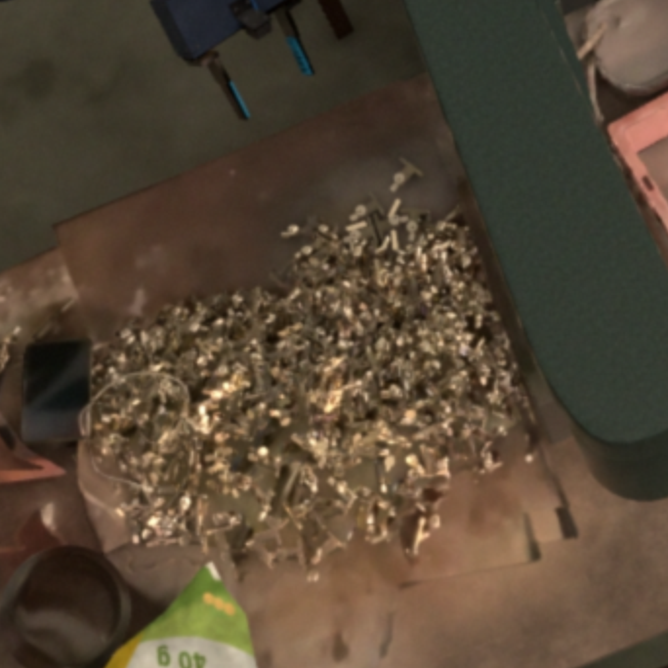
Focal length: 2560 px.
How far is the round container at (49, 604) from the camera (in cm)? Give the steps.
Real size: about 16.7 cm
Edges: (0, 612), (130, 612)
Size in the image = 130 - 0 = 130 px
Distance = focal length * real size / size in the image = 2560 * 16.7 / 130 = 328.9 cm
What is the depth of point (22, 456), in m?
3.21
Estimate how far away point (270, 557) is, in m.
3.18
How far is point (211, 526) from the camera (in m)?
3.20
